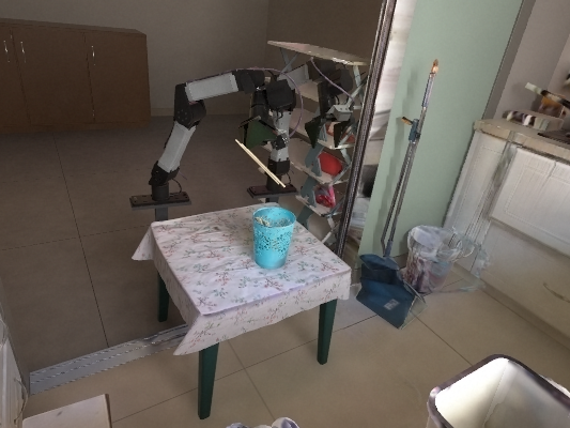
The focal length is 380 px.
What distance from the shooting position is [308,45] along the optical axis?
1929mm

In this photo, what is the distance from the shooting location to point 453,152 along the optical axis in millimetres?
1785

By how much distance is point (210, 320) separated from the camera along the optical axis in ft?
3.214

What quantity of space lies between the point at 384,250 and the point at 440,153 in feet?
1.691

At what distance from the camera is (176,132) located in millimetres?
1276

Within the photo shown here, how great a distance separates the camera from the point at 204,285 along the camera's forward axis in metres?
1.074

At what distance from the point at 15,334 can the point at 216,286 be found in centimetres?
62.0

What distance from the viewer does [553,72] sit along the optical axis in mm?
1898

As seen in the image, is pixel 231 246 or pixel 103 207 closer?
pixel 231 246

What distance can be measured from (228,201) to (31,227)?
1.047 m

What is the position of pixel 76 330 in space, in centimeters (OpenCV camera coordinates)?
(-76.2, 42.5, 143.2)

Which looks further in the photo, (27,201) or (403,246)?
(27,201)

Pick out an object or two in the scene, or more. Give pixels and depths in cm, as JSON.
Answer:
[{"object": "waste bin", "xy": [429, 270], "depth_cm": 177.3}, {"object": "dustpan", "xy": [386, 309], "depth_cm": 169.3}, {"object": "teal perforated utensil cup", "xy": [261, 258], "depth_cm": 116.2}]

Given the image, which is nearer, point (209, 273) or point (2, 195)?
point (209, 273)

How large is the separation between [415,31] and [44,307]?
172.0 centimetres

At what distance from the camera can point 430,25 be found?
4.446 ft

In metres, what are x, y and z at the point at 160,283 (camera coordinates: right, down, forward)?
(-0.446, 0.249, 1.400)

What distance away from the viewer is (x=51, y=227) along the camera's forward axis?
200.6 cm
